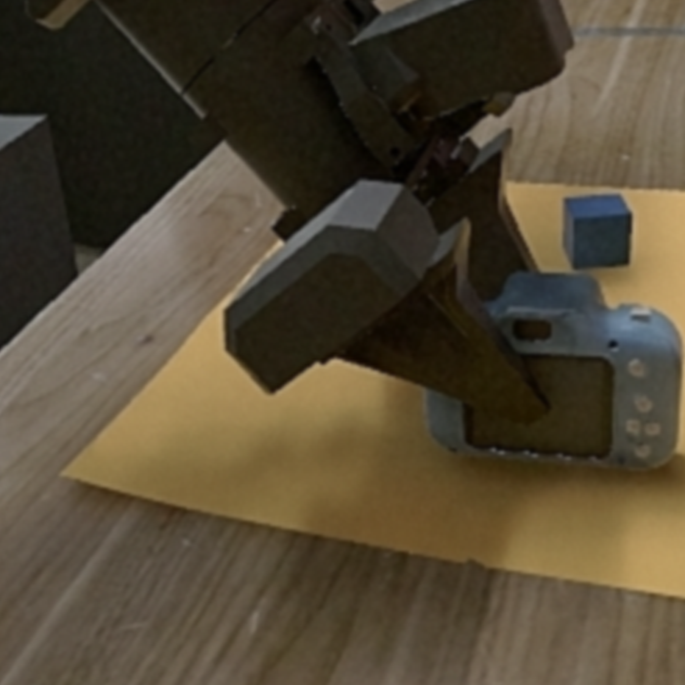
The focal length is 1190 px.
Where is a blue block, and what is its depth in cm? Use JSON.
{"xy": [611, 235], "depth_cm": 51.7}
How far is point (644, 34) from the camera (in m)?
0.838
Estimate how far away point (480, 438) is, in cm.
40.4
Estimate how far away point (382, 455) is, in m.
0.421
